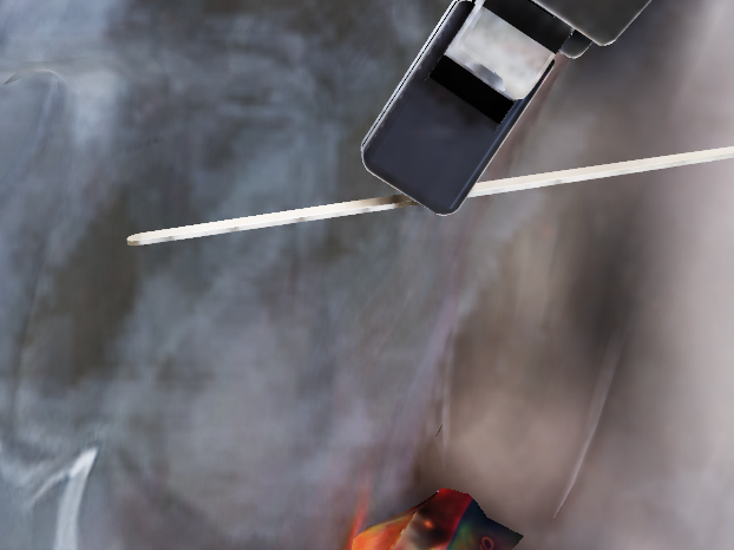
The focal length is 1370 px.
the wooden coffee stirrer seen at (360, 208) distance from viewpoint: 272 mm
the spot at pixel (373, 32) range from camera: 425 mm
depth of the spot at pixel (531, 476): 486 mm
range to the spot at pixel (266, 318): 436 mm
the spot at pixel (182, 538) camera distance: 434 mm
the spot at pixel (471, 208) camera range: 444 mm
